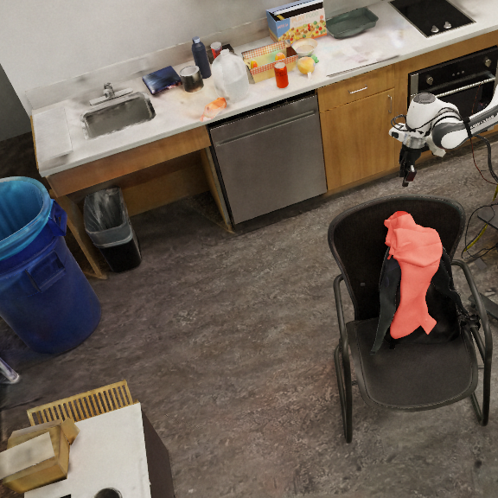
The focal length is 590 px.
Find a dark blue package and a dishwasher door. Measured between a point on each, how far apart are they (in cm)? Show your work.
Dark blue package: at (157, 80), depth ≈ 327.6 cm
Dishwasher door: at (288, 168), depth ≈ 341.4 cm
Gap in the image plane ≈ 85.7 cm
Depth gap = 341.4 − 327.6 = 13.8 cm
Total distance = √(gap in the image plane² + depth gap²) = √(85.7² + 13.8²) = 86.8 cm
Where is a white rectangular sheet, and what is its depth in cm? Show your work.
Location: (51, 129)
Opposite edges: (35, 137), (69, 130)
Span in the image = √((69 − 35)² + (137 − 130)²) = 35 px
Actual span ≈ 18.0 cm
Depth = focal length × actual span / span in the image = 590 × 18.0 / 35 = 303.4 cm
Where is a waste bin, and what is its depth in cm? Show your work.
Location: (108, 233)
Opposite edges: (97, 191), (122, 271)
Span in the image = √((122 − 97)² + (271 − 191)²) = 84 px
Actual span ≈ 50.0 cm
Depth = focal length × actual span / span in the image = 590 × 50.0 / 84 = 351.2 cm
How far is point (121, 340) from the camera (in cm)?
324.9
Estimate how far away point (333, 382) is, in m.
2.90
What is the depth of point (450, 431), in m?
2.65
